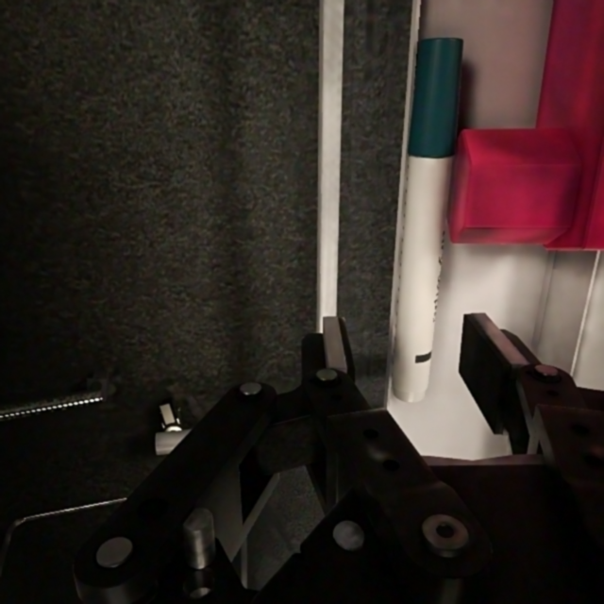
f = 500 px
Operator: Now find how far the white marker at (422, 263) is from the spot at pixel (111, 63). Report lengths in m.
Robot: 0.713 meters
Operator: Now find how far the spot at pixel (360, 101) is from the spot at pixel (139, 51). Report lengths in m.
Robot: 0.345 meters
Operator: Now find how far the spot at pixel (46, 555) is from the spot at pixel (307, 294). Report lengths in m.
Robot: 0.743 meters
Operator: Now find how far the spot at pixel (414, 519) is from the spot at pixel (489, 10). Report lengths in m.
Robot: 0.173 meters
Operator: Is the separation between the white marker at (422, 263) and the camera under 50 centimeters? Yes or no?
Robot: Yes
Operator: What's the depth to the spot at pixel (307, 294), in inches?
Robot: 36.2 inches
